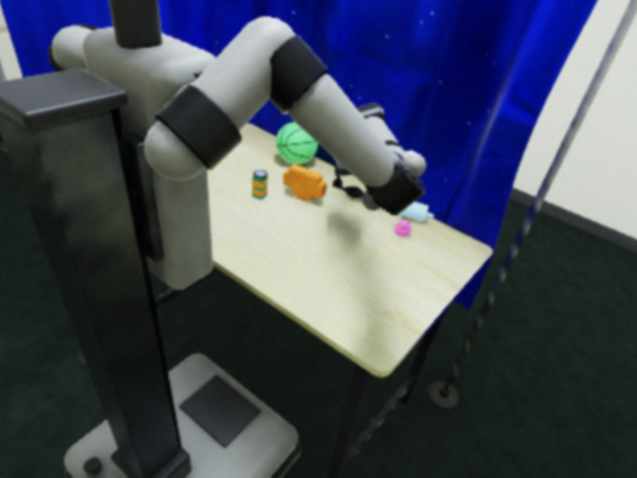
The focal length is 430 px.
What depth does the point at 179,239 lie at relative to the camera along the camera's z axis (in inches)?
29.15

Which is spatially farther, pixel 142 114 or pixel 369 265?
pixel 369 265

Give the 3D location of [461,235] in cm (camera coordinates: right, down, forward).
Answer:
(41.5, -1.1, 123.5)

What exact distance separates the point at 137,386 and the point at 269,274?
0.353 metres

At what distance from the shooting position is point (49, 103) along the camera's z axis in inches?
20.71

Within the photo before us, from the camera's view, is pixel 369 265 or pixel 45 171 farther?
pixel 369 265

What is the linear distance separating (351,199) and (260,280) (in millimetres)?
445

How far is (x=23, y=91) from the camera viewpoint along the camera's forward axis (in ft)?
1.783

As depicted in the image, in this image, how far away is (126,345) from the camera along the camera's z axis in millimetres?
805

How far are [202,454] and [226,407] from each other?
0.148m

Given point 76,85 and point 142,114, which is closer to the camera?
point 76,85

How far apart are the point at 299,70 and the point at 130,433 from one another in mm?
823

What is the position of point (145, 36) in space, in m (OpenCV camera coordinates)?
(-0.230, -0.270, 0.593)

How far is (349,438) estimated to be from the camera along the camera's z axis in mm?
1092

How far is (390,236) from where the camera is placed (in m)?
1.195

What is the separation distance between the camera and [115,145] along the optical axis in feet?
1.992

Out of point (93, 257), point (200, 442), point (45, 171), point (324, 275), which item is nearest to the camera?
point (45, 171)

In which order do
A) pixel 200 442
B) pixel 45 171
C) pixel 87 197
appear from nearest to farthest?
pixel 45 171, pixel 87 197, pixel 200 442

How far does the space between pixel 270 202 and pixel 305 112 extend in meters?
0.696

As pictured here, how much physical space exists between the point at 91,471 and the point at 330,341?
0.760m

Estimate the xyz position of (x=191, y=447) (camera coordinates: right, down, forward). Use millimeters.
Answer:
(-356, 587, 1246)

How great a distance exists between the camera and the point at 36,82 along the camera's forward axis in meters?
0.568

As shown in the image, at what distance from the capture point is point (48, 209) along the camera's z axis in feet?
1.978
